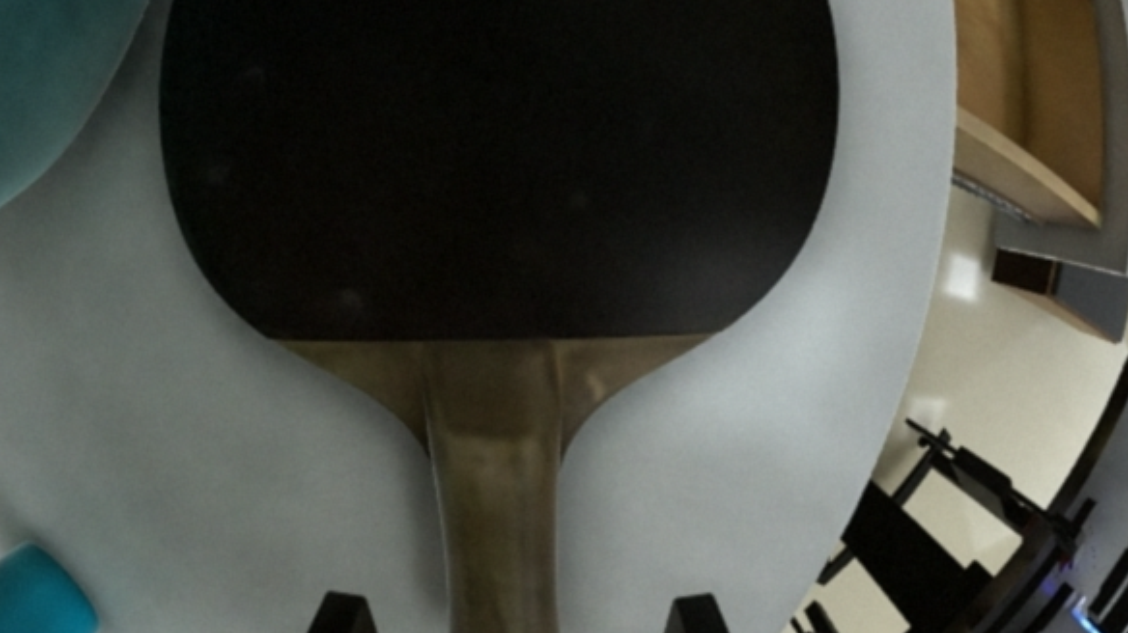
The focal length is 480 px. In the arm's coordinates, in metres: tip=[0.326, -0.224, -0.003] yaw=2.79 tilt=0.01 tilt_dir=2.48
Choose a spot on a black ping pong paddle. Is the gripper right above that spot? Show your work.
Black ping pong paddle: pixel (534, 43)
Where the gripper would land: (518, 567)
Gap right in the image ≈ 0.002 m
Gap up in the image ≈ 0.104 m
Image right, in the arm's axes = (cos(yaw), sin(yaw)) = (cos(2.79), sin(2.79)) = (-0.939, 0.344)
Image up, in the arm's axes = (-sin(yaw), cos(yaw)) = (-0.344, -0.939)
Move = gap right × image right + gap up × image up = 0.002 × (-0.939, 0.344) + 0.104 × (-0.344, -0.939) = (-0.038, -0.097) m
New position = tip + move = (0.326, -0.224) + (-0.038, -0.097) = (0.288, -0.321) m
Distance to move = √((-0.038)² + (-0.097)²) = 0.104 m
Lined up (within 0.02 m)? 0.104 ≥ 0.02, so no
